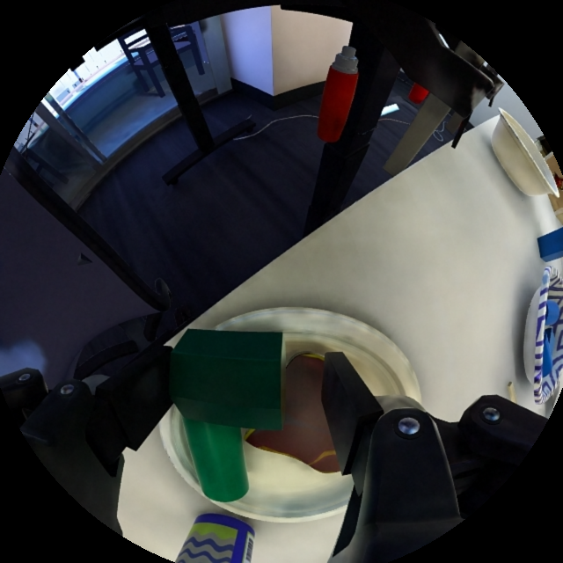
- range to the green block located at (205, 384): 5.9 centimeters
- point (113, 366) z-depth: 80.1 centimeters
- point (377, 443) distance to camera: 2.3 centimeters
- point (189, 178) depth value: 97.3 centimeters
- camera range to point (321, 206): 44.7 centimeters
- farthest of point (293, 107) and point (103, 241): Point (293, 107)
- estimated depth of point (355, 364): 9.8 centimeters
